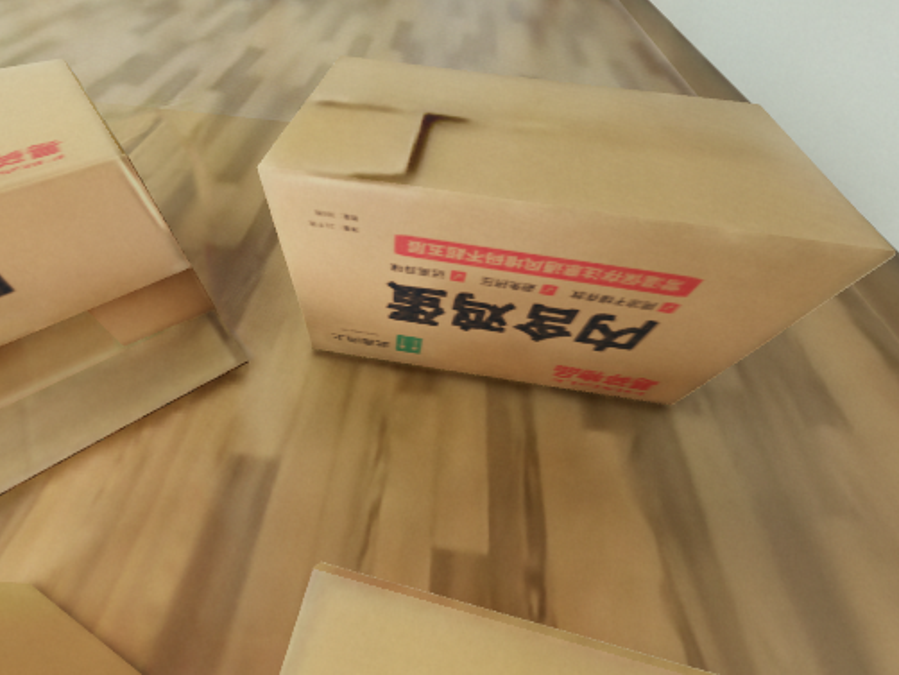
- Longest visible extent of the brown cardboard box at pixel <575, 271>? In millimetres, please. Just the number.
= 610
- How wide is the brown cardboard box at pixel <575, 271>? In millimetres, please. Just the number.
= 435
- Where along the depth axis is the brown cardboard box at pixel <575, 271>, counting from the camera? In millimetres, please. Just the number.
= 420
